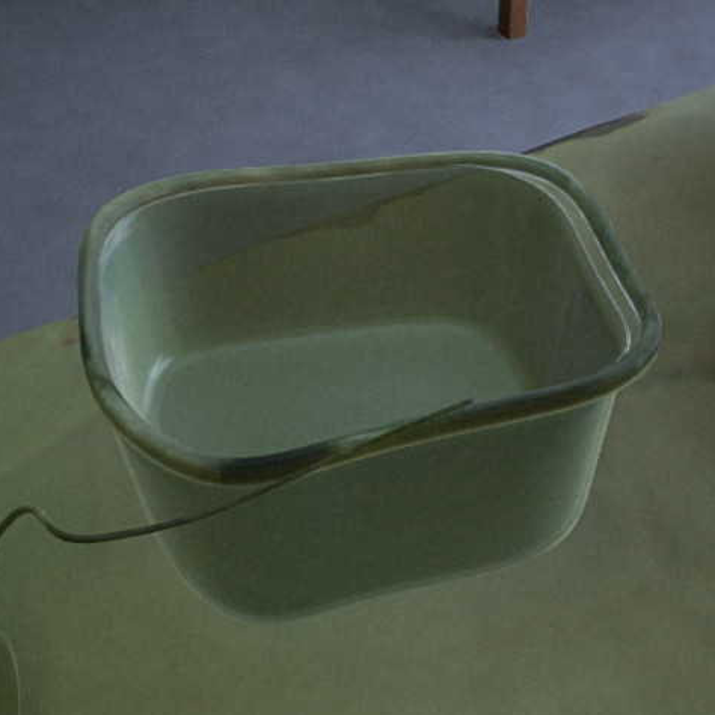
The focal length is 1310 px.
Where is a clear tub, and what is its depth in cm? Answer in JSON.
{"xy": [359, 331], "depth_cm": 44.7}
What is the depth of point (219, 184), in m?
0.406
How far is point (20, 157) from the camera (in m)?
1.828
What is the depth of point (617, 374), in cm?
32.6
